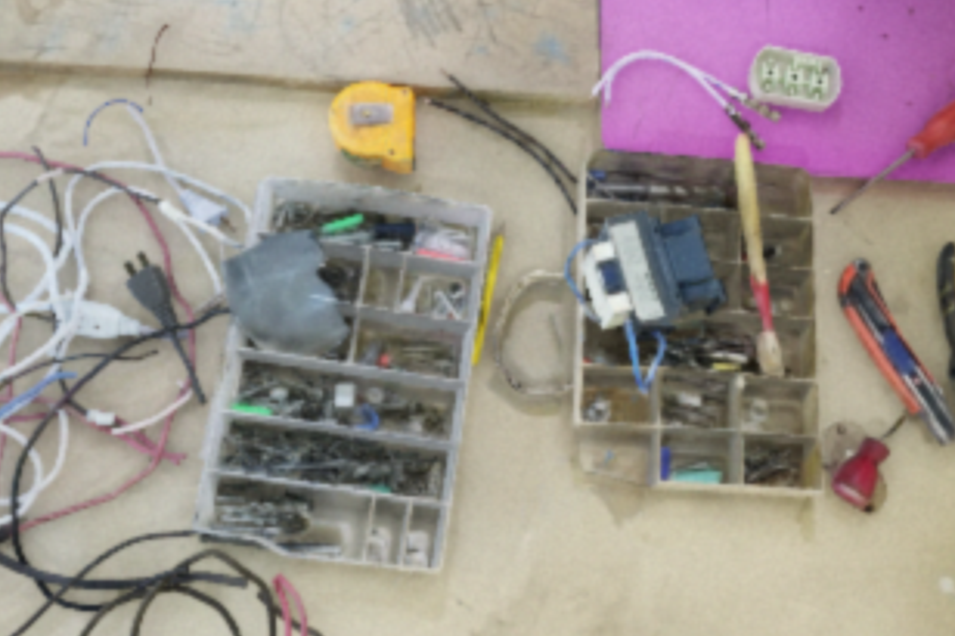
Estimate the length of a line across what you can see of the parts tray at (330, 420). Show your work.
Physical span ≈ 28.2 cm
Edge pixels: (314, 558), (368, 186)
Span in pixels = sqrt((368 - 314)^2 + (558 - 186)^2) = 376 px
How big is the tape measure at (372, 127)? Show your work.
Physical span ≈ 7.0 cm
Edge pixels: (372, 83), (372, 169)
Span in pixels = 169 - 83 = 86 px
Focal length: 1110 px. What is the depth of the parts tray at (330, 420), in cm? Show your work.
Depth = focal length * physical span / span in pixels = 1110 * 28.2 / 376 = 83.2 cm
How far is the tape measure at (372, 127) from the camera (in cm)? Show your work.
Depth = focal length * physical span / span in pixels = 1110 * 7.0 / 86 = 90.3 cm
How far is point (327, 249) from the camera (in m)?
0.85
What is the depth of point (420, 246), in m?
0.87
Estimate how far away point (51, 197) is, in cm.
87.3
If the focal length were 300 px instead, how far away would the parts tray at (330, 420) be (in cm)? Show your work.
Depth = focal length * physical span / span in pixels = 300 * 28.2 / 376 = 22.5 cm
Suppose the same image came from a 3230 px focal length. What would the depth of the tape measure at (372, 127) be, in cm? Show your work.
Depth = focal length * physical span / span in pixels = 3230 * 7.0 / 86 = 262.9 cm
